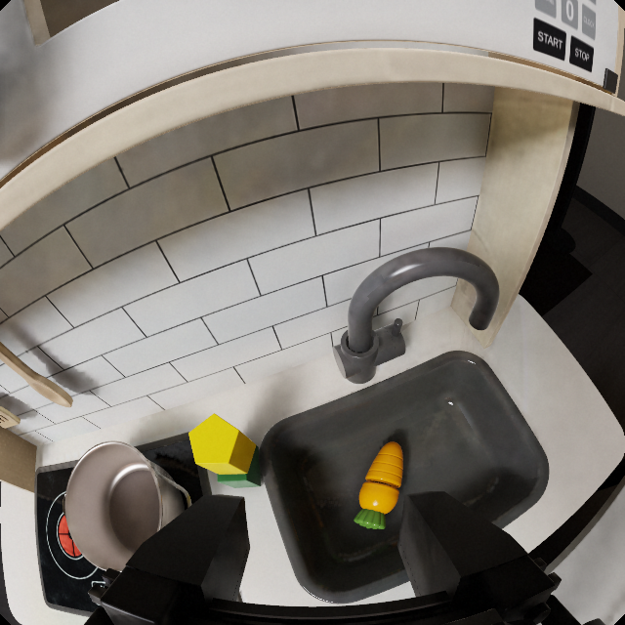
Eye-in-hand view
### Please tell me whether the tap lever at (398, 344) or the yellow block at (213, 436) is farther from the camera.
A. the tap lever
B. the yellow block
A. the tap lever

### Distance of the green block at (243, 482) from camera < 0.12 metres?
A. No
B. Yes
A. No

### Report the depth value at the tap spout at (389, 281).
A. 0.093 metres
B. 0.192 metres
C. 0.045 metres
B. 0.192 metres

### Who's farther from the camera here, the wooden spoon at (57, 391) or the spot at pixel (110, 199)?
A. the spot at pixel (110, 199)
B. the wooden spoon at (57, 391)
B. the wooden spoon at (57, 391)

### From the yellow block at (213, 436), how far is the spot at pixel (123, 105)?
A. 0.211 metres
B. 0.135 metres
A. 0.211 metres

